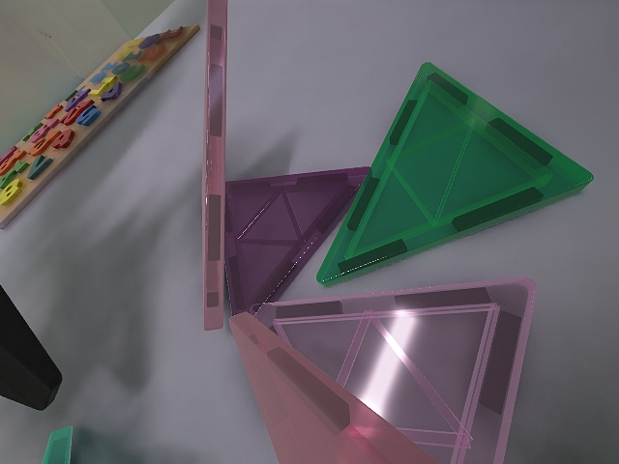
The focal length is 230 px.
Range to point (x=522, y=221)?
Around 0.066 m
Find the depth of point (x=46, y=116).
Around 0.306 m
How far is the wooden number puzzle board at (x=22, y=165) from where the picture was taken?
Around 0.229 m
Distance between the pink triangle tile at (x=211, y=238) and the wooden number puzzle board at (x=22, y=165) please
Around 0.344 m
Is point (x=67, y=246) more remote from the camera than point (x=308, y=152)? (yes/no)
Yes
